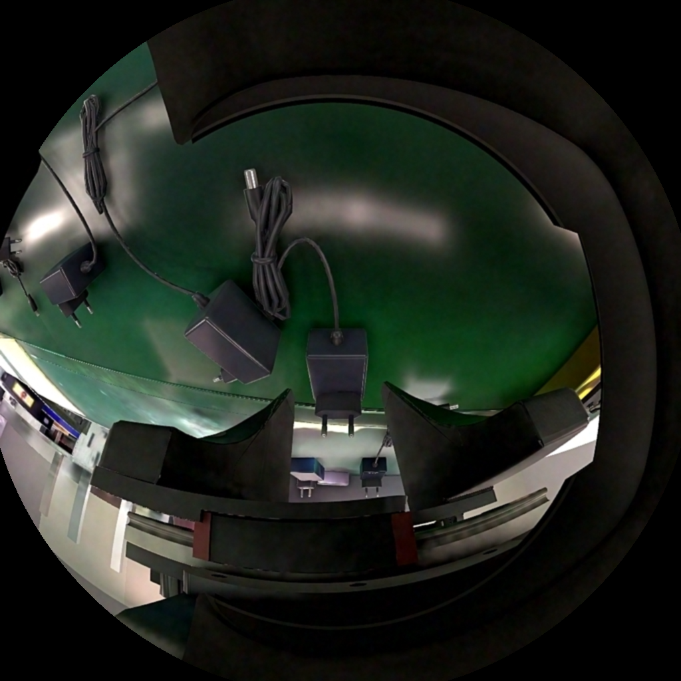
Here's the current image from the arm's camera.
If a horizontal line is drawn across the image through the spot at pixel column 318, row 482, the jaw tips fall above it.
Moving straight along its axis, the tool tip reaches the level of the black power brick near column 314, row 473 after 1.7 cm.
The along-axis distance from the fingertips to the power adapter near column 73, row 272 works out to 2.4 cm.
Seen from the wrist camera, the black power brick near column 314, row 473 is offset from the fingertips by 3.7 cm left.
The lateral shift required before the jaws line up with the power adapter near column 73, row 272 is 17.6 cm left.
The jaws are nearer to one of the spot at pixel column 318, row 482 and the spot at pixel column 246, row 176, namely the spot at pixel column 246, row 176.
